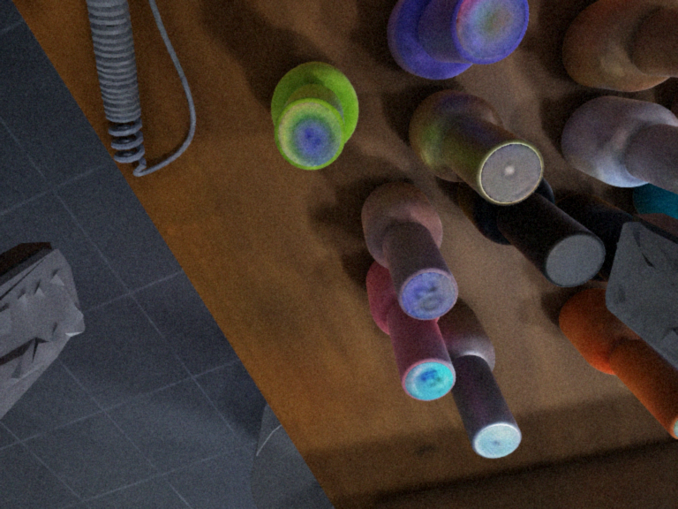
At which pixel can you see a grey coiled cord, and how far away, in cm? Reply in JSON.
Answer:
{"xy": [109, 35], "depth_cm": 14.2}

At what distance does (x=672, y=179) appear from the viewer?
136 millimetres

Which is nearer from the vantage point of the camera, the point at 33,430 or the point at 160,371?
the point at 160,371

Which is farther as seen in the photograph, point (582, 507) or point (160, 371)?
point (160, 371)

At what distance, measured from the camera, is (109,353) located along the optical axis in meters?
1.24

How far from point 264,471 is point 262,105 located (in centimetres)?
97.1

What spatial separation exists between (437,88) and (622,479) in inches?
9.80

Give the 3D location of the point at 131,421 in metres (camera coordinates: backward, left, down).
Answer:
(-1.352, 0.637, 0.512)

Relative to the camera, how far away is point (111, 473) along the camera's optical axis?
144.6 centimetres

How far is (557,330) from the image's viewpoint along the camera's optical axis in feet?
0.76

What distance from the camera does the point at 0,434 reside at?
1.36 m

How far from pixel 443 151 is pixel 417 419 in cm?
16.9

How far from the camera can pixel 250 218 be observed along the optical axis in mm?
202

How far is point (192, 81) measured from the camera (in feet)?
0.58

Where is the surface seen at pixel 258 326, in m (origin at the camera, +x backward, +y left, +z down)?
(-0.227, 0.042, 0.037)

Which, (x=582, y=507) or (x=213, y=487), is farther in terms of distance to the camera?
(x=213, y=487)

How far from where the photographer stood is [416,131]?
0.17 meters

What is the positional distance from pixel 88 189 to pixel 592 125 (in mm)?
1118

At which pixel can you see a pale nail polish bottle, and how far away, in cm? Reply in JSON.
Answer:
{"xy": [605, 148], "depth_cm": 16.1}
